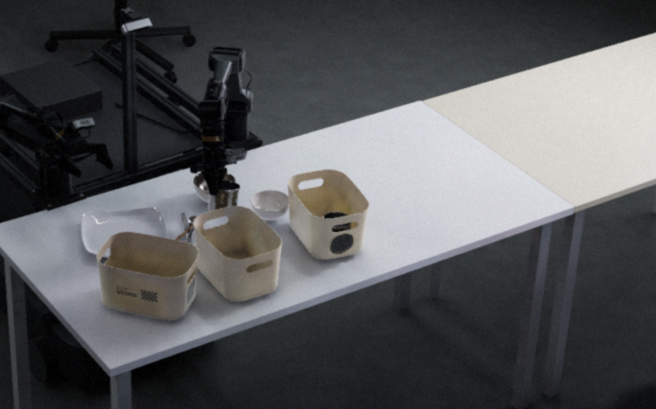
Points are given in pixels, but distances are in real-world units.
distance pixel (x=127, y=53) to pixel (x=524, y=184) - 1.23 m
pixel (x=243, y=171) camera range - 5.03 m
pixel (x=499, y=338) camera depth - 5.64 m
